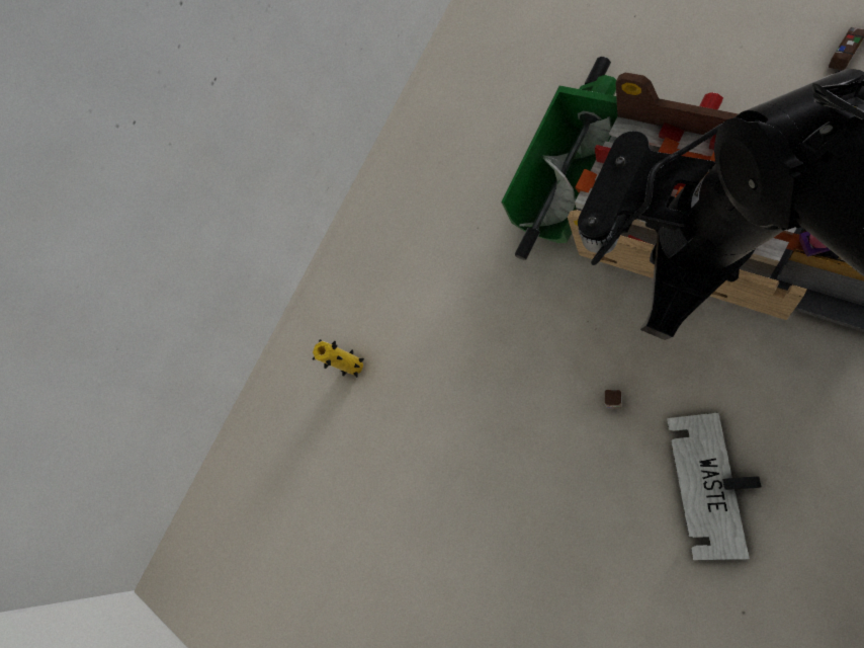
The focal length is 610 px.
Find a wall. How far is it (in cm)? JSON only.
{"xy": [699, 468], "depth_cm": 57.1}
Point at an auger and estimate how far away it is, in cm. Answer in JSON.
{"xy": [595, 134], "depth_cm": 62.4}
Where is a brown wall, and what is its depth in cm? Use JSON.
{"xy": [680, 120], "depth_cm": 55.0}
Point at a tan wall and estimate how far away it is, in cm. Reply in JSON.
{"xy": [772, 297], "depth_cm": 49.3}
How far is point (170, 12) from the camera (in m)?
0.507
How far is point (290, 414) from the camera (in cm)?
78.4
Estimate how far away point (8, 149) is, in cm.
45.6
